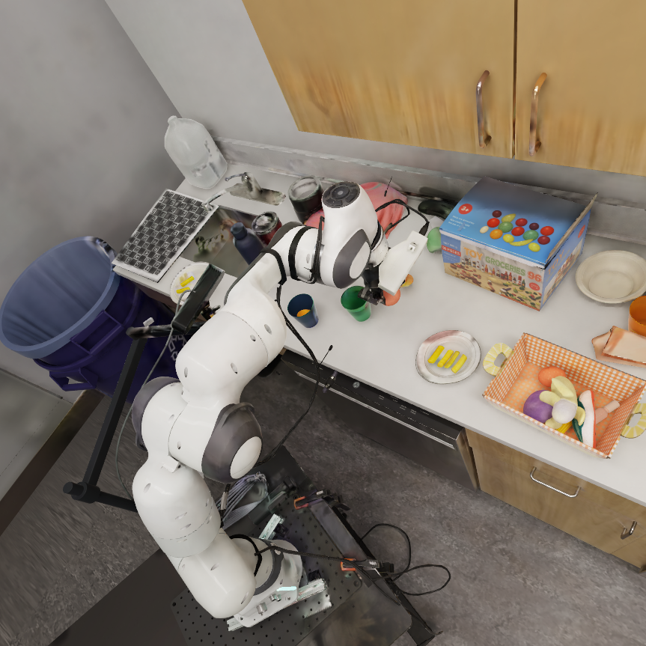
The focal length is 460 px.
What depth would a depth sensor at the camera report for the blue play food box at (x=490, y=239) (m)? 1.09m
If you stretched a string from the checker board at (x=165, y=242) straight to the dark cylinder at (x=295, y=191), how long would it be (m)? 0.57m
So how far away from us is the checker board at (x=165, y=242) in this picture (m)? 1.82m
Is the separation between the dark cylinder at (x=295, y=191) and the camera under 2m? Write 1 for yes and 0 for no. 1
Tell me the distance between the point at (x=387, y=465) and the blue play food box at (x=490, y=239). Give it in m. 1.18m
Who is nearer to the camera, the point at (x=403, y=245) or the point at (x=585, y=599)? the point at (x=403, y=245)
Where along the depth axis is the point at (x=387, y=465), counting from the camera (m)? 1.94m
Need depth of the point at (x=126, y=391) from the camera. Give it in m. 1.16m
